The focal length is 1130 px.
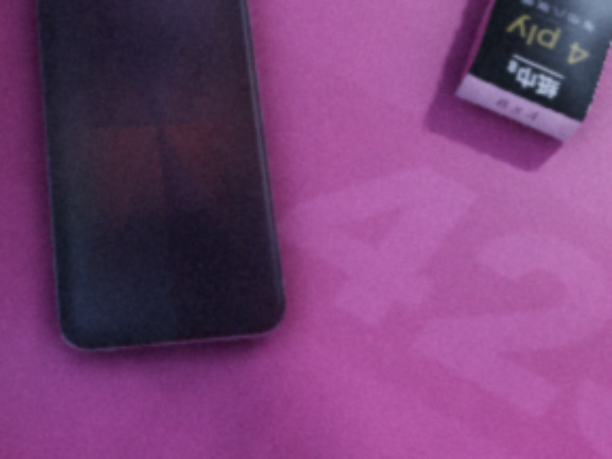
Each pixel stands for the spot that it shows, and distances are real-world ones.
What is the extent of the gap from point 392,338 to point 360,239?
3.8 centimetres

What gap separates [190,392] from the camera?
0.38 metres

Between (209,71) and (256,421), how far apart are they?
12.6 centimetres

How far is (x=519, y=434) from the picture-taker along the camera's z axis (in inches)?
15.51

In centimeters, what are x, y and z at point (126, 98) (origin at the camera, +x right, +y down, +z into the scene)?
(-6.3, -4.6, 39.8)

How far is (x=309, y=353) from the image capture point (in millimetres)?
391

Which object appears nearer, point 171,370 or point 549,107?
point 171,370

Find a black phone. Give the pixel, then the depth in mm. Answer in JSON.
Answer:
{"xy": [120, 11], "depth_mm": 409}

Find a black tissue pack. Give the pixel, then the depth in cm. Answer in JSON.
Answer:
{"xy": [545, 30], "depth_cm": 42.2}

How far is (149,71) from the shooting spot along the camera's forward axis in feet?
1.32

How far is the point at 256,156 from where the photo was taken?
0.40 meters

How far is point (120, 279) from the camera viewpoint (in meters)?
0.38

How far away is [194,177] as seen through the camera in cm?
39.3

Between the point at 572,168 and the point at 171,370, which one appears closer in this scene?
the point at 171,370

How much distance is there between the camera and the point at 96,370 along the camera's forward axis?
1.237ft

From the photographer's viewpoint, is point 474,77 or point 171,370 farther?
point 474,77

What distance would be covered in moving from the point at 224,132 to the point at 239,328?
0.233ft

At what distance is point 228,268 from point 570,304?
127mm

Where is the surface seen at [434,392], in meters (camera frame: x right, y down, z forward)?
(0.045, 0.057, 0.394)
